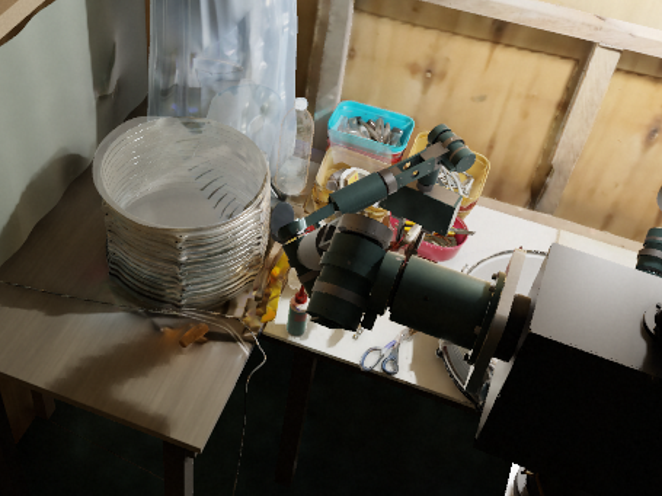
Prompt: Give me the direct distance from the clear plastic bottle at pixel (300, 128) to the turquoise tub at pixel (374, 115). I need it in m.
Response: 0.33

Prompt: Check whether the turquoise tub at pixel (374, 115) lies at a greater depth than the surface at (557, 463). True or false?
Response: true

Prompt: Please compute the straight-line distance between the surface at (511, 486) and the plastic tub at pixel (342, 134). I need it in m.
Response: 1.00

Prompt: Please report the distance between the lens and the surface at (655, 469). I need it in m.
Response: 1.07

Prompt: Quick one: depth of the surface at (397, 259) in m?
Response: 1.11

Prompt: What depth does the camera see the clear plastic bottle at pixel (300, 128) at in m?
Response: 1.91

